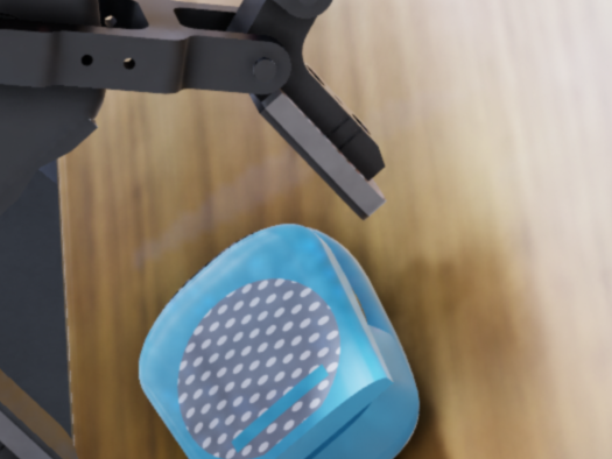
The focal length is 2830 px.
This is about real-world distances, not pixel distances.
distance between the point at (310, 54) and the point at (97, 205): 6.7 centimetres
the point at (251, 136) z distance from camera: 69.5 centimetres
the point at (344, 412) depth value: 60.9 centimetres
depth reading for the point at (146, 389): 65.1 centimetres
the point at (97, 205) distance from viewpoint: 71.1 centimetres
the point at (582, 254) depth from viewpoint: 62.9 centimetres
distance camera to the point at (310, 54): 69.8 centimetres
